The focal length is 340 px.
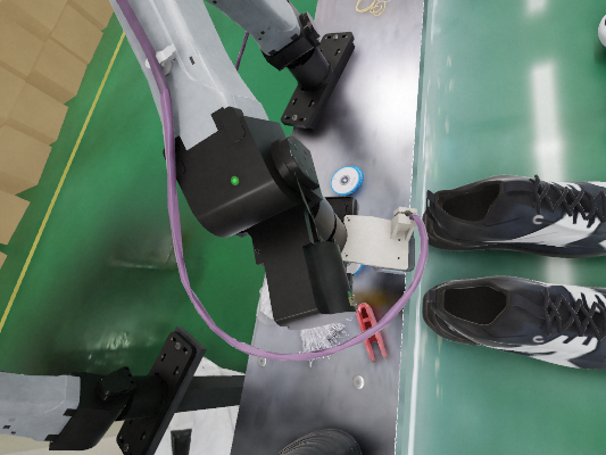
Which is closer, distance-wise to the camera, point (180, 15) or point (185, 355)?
point (180, 15)

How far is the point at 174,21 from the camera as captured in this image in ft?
0.692

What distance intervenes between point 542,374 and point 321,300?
0.928ft

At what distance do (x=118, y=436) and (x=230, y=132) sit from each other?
0.600 m

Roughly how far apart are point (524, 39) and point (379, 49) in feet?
0.730

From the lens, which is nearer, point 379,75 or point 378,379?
point 378,379

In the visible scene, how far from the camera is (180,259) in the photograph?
0.247 metres

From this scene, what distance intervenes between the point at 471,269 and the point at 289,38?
1.321 ft

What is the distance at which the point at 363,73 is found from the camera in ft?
1.966

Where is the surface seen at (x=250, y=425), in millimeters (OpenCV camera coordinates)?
(-74, 280, 475)

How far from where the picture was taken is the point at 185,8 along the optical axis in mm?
218

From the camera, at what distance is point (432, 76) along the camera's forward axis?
1.807 feet

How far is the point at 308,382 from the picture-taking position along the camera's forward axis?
0.453 metres

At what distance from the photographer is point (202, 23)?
23.1 centimetres

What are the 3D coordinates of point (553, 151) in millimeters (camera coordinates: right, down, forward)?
(314, -95, 419)

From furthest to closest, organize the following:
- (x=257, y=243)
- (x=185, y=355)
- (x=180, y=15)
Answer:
(x=185, y=355)
(x=257, y=243)
(x=180, y=15)

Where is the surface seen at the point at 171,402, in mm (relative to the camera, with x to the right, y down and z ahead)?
(-212, 280, 542)

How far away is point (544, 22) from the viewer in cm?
48.4

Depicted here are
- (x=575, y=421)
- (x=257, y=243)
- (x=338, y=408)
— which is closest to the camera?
(x=257, y=243)

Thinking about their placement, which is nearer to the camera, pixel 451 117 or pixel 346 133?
pixel 451 117

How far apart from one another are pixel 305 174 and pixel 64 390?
43.2cm

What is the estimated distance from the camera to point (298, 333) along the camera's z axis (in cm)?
48.7

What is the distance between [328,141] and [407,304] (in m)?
0.306
